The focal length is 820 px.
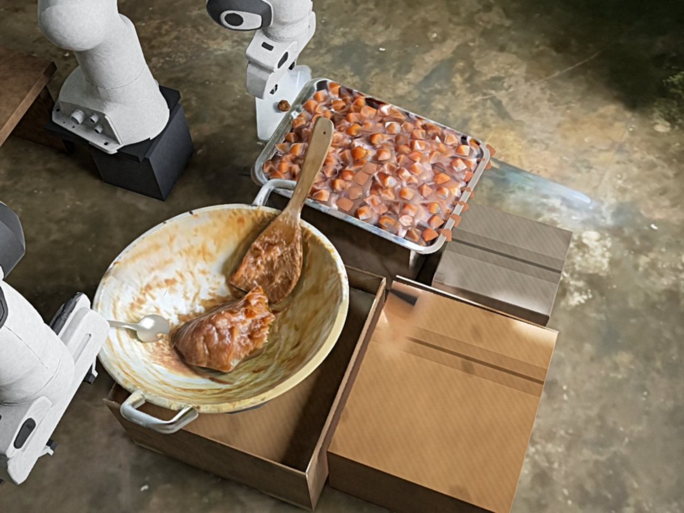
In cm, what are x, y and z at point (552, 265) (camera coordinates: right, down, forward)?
(35.2, 1.5, 137.1)

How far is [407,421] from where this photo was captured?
1.215 m

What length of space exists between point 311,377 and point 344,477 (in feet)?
0.540

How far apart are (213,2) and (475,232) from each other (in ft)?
1.928

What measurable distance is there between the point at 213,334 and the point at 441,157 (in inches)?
19.58

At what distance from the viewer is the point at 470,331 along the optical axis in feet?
4.223

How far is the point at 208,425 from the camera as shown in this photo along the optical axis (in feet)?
4.188

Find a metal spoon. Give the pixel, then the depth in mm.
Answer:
(151, 328), 1256 mm

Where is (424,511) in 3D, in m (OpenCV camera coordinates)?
(0.128, 0.396, 1.275)

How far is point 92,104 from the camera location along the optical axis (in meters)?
1.479

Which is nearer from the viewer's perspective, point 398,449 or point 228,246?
point 398,449

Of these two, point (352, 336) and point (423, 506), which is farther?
point (352, 336)

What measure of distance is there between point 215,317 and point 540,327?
507 millimetres

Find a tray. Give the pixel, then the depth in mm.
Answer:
(309,87), 1496 mm

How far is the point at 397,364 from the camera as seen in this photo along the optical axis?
1.261 m

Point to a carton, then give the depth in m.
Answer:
(457, 418), 1.216 m

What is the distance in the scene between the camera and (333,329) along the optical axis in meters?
1.183

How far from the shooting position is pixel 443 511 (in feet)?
4.058

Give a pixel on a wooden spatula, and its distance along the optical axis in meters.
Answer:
(256, 268), 1.332 meters

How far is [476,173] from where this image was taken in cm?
139.9

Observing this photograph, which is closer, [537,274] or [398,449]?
[398,449]
